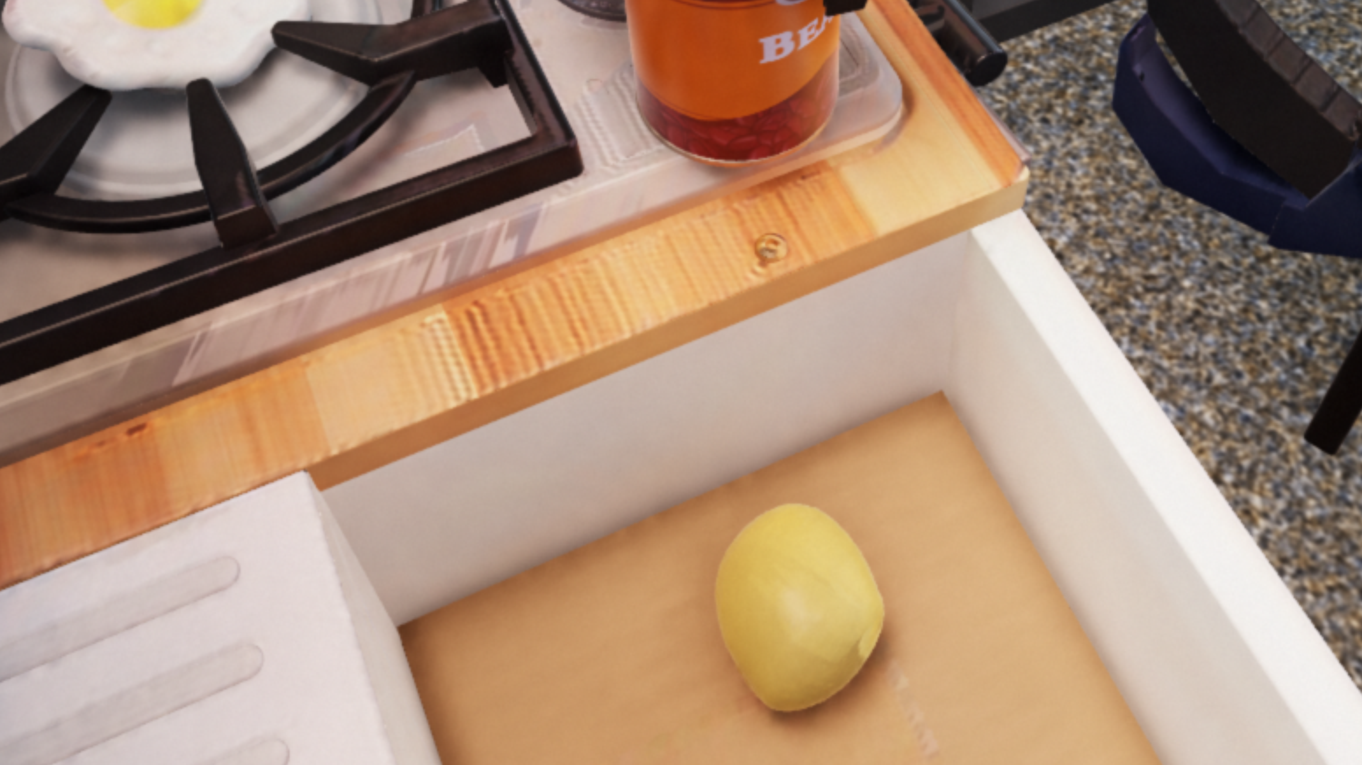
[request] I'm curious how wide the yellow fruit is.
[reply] Maybe 36 mm.
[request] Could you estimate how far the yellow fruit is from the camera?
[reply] Roughly 332 mm.
